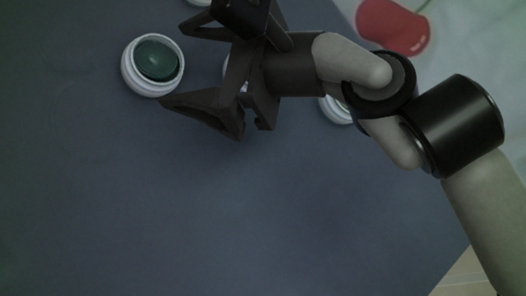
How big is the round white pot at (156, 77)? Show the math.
Actual size ~ 6.6 cm
Edge pixels: (124, 79), (181, 51)
Size in pixels = sqrt((181 - 124)**2 + (79 - 51)**2) = 64 px
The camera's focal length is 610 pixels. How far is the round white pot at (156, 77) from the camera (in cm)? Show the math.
Distance from the camera = focal length * actual size / size in pixels = 610 * 6.6 / 64 = 62.9 cm
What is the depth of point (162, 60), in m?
0.628
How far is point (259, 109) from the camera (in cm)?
50.8
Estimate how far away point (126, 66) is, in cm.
61.1
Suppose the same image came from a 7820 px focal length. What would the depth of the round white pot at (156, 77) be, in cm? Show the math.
Distance from the camera = focal length * actual size / size in pixels = 7820 * 6.6 / 64 = 806.4 cm
